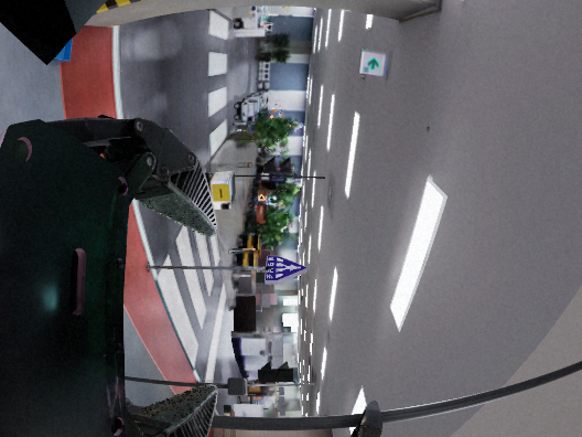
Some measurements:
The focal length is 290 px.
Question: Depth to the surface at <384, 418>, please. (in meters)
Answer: 0.300 m

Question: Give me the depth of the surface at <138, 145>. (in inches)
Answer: 4.3 in

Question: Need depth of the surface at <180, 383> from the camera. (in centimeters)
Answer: 113.1 cm

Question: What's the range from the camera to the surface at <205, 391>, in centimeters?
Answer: 14.8 cm

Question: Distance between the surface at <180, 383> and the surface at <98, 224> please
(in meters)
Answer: 1.370 m

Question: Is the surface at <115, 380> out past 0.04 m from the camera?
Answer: yes

